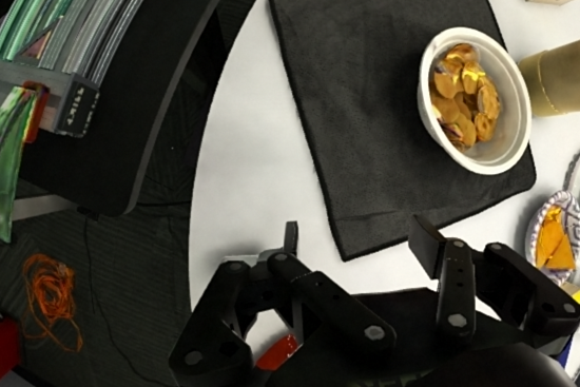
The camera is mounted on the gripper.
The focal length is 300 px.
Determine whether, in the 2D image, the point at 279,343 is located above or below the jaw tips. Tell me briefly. The point at 279,343 appears below the jaw tips in the 2D image.
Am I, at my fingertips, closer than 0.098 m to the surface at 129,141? No
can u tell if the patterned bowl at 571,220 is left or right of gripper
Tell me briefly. The patterned bowl at 571,220? right.
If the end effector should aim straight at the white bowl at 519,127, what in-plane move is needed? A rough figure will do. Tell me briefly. 0.22 m right and 0.06 m up, roughly.
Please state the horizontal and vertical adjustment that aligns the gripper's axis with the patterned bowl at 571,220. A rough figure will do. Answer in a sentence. It's 0.40 m right and 0.06 m down in the gripper's frame.
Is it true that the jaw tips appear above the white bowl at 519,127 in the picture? No.
